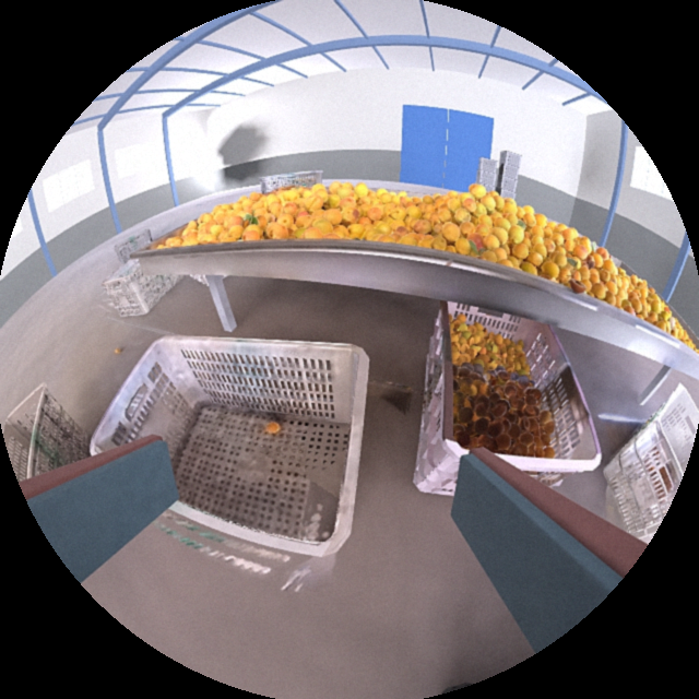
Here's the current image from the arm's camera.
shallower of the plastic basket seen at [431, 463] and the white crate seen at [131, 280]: The plastic basket
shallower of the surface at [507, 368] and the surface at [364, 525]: The surface at [364, 525]
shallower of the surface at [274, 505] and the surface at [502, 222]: The surface at [502, 222]
